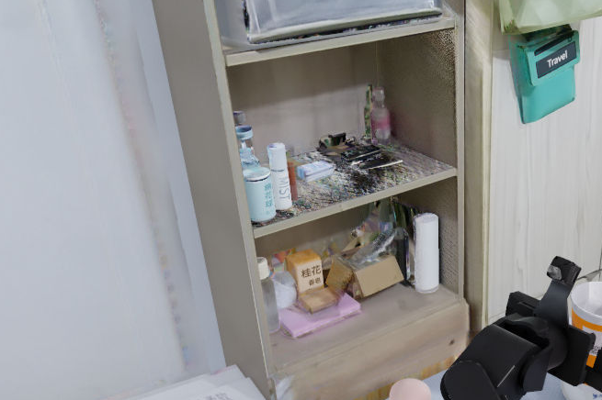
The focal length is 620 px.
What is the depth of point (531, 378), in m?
0.641
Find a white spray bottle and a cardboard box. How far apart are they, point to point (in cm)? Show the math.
White spray bottle: pixel (282, 176), depth ≈ 111.7 cm
Cardboard box: pixel (369, 277), depth ≈ 141.0 cm
Gap across the image ≈ 24.8 cm
Depth gap = 141.0 - 111.7 = 29.3 cm
Distance = √(gap across the image² + depth gap²) = √(24.8² + 29.3²) = 38.4 cm
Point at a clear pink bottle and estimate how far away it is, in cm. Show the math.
Pixel: (376, 125)
Edges: (378, 87), (381, 144)
Size in pixels = √((381 - 378)² + (144 - 87)²) = 57 px
Real size ≈ 13.1 cm
Depth = focal length × real size / size in pixels = 620 × 13.1 / 57 = 142.5 cm
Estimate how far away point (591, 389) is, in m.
0.836
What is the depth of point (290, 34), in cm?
99.4
